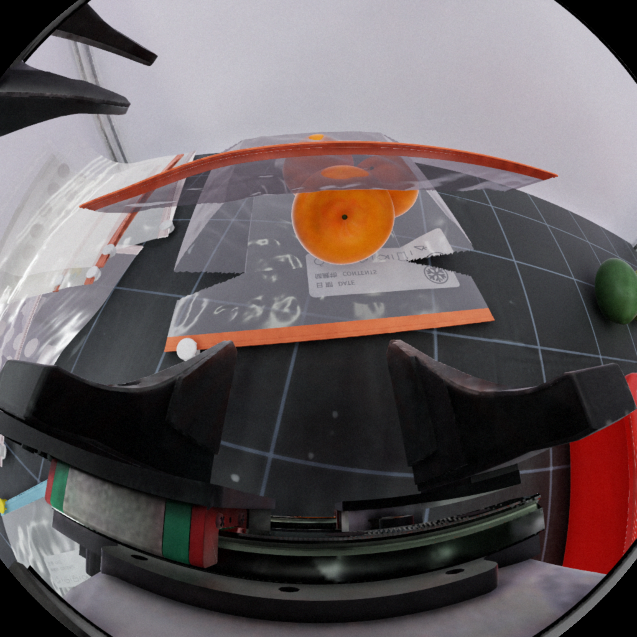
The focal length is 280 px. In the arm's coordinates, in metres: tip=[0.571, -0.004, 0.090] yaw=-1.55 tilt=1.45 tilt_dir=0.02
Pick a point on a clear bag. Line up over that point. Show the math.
Clear bag: pixel (229, 217)
Spot straight below the gripper: (314, 376)
Error right in the image ≈ -0.088 m
Error up in the image ≈ 0.159 m
Image right, in the arm's axes = (cos(yaw), sin(yaw)) = (cos(-1.55), sin(-1.55)) = (0.021, -1.000)
Image up, in the arm's axes = (-sin(yaw), cos(yaw)) = (1.000, 0.021)
Move = error right · image right + error up · image up = -0.088 · (0.021, -1.000) + 0.159 · (1.000, 0.021) = (0.157, 0.091) m
Goal = tip + move = (0.571, -0.004) + (0.157, 0.091) = (0.728, 0.087) m
Length of the move = √(0.157² + 0.091²) = 0.181 m
Lined up already (within 0.02 m)? 0.181 ≥ 0.02, so no
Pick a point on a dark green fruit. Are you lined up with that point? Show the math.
Dark green fruit: pixel (614, 285)
Spot straight below the gripper: (314, 376)
Error right in the image ≈ 0.333 m
Error up in the image ≈ 0.057 m
Image right, in the arm's axes = (cos(yaw), sin(yaw)) = (cos(-1.55), sin(-1.55)) = (0.021, -1.000)
Image up, in the arm's axes = (-sin(yaw), cos(yaw)) = (1.000, 0.021)
Move = error right · image right + error up · image up = 0.333 · (0.021, -1.000) + 0.057 · (1.000, 0.021) = (0.064, -0.332) m
Goal = tip + move = (0.571, -0.004) + (0.064, -0.332) = (0.635, -0.336) m
Length of the move = √(0.064² + (-0.332)²) = 0.338 m
Lined up (within 0.02 m)? 0.338 ≥ 0.02, so no
